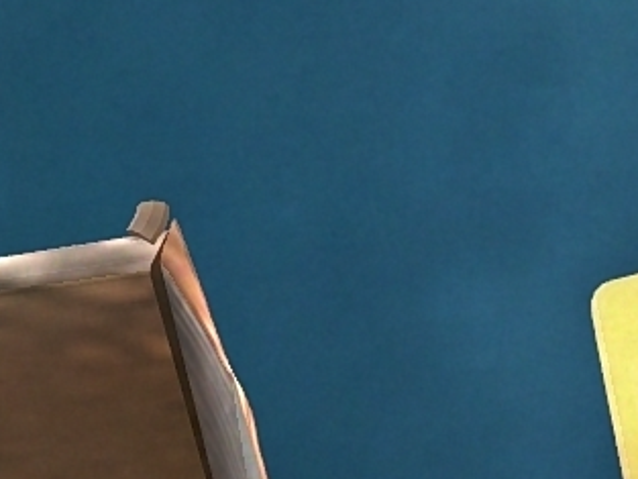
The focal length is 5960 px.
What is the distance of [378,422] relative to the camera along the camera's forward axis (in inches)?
24.09

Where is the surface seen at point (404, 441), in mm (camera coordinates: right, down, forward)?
(9, 21, 611)

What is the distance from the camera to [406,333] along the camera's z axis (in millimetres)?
615

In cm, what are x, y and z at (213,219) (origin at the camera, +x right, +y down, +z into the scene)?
(-1.1, -0.2, 62.2)

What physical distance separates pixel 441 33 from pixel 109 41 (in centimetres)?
3.5

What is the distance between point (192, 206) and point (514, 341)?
0.123 ft

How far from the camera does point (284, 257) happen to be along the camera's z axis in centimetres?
62.0

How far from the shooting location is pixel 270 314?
618 mm

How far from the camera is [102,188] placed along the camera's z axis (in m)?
0.62

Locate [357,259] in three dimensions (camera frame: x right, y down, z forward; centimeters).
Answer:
(0.4, 0.2, 61.9)

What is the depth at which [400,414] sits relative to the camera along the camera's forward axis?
0.61 m

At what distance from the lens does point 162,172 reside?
62.5 centimetres

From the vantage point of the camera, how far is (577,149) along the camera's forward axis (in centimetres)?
62.0

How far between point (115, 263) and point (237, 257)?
16.2cm

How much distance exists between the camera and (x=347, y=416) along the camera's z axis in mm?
612
